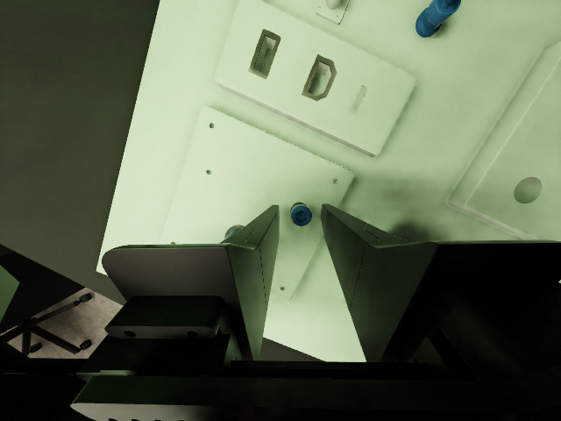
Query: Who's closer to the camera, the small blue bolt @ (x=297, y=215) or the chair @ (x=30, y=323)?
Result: the small blue bolt
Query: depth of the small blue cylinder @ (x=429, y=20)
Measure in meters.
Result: approximately 0.098 metres
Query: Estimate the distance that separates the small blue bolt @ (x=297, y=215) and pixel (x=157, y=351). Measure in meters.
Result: approximately 0.085 metres
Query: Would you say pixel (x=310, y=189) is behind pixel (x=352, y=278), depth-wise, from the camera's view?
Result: yes
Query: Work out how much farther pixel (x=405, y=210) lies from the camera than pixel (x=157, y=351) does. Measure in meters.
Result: approximately 0.092 metres
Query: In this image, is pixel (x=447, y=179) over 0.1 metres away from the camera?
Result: yes
